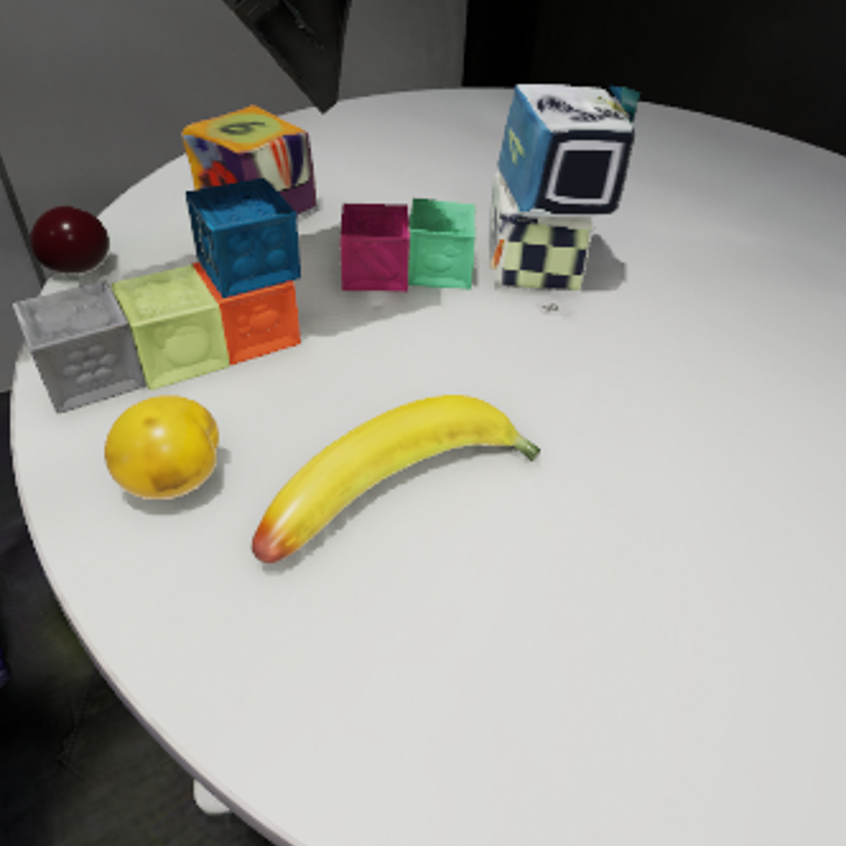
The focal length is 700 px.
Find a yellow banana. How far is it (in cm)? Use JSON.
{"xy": [411, 444], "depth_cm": 42.0}
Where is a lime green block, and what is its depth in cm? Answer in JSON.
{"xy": [169, 335], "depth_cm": 45.5}
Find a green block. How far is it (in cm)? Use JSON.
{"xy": [429, 225], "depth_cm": 57.9}
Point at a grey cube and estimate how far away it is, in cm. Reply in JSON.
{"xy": [64, 327], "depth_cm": 43.0}
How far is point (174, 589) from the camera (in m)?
0.36
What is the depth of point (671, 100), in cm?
137.7
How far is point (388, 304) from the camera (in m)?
0.57
